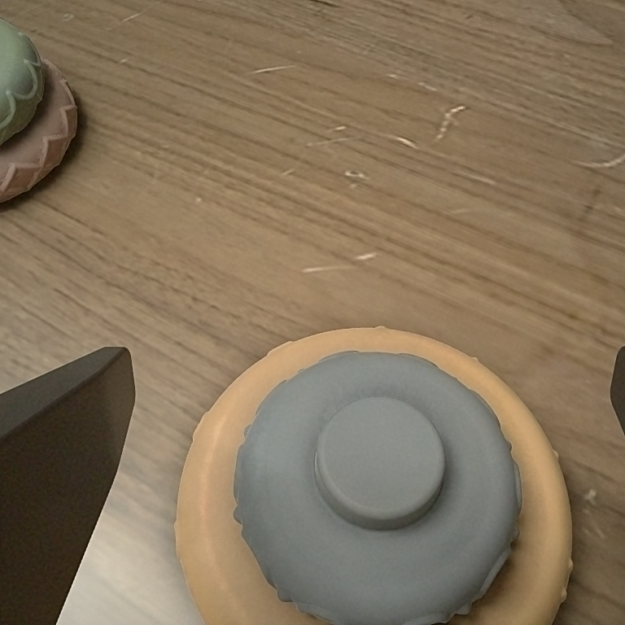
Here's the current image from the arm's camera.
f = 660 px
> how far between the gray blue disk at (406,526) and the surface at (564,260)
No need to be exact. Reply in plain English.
Looks like 12 cm.
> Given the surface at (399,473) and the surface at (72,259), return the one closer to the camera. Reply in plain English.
the surface at (399,473)
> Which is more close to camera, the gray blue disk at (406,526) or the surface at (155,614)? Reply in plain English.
Should be the gray blue disk at (406,526).
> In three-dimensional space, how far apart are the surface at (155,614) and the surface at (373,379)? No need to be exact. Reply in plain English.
About 8 cm, straight-line.
